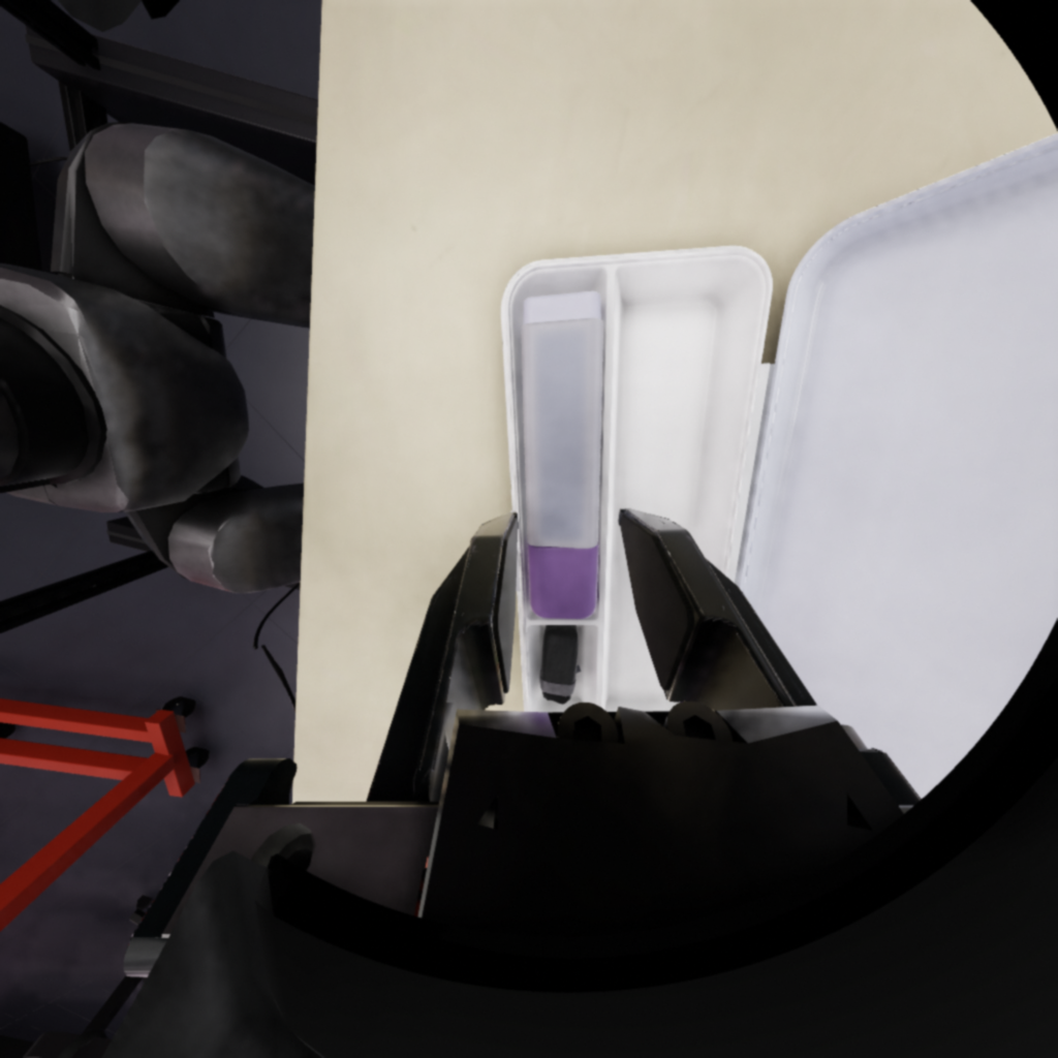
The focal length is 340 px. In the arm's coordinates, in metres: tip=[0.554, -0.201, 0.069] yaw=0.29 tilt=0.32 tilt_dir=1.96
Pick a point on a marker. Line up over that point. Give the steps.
Marker: pixel (550, 462)
Going straight down, the gripper lands at: (566, 506)
Error right in the image ~ -0.005 m
Error up in the image ~ 0.016 m
Image right, in the arm's axes = (cos(yaw), sin(yaw)) = (cos(0.29), sin(0.29)) = (0.958, 0.286)
Image up, in the arm's axes = (-sin(yaw), cos(yaw)) = (-0.286, 0.958)
Move = error right * image right + error up * image up = -0.005 * (0.958, 0.286) + 0.016 * (-0.286, 0.958) = (-0.009, 0.014) m
Target = tip + move = (0.554, -0.201) + (-0.009, 0.014) = (0.545, -0.187) m
Length of the move = sqrt((-0.009)**2 + 0.014**2) = 0.017 m
Lined up already (within 0.02 m)? 0.017 < 0.02, so yes
